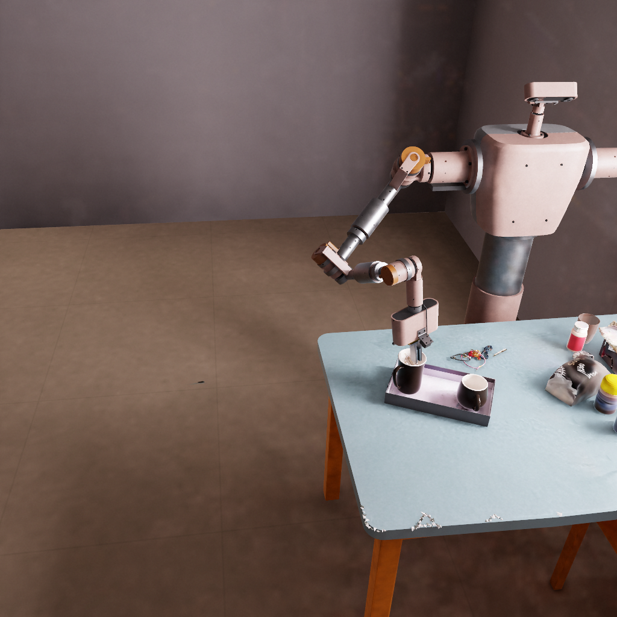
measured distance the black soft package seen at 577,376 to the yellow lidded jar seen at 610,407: 0.1 m.
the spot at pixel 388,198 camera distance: 1.9 m.
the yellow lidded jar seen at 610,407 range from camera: 1.7 m.
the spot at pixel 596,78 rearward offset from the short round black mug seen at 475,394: 0.9 m.
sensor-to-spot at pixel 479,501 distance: 1.5 m.
